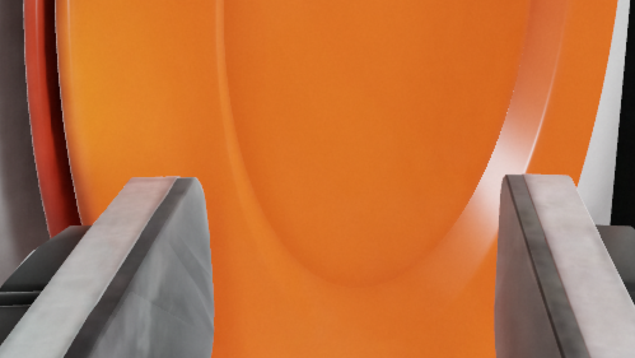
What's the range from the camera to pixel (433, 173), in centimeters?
Looks like 25.0 centimeters.
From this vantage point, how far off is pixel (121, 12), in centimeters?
The depth is 12.1 centimeters.
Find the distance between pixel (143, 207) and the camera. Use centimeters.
Roughly 7.8 centimeters.
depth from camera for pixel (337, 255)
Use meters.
I'd estimate 0.213 meters.
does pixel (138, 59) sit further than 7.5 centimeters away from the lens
Yes.
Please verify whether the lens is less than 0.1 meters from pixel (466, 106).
No.
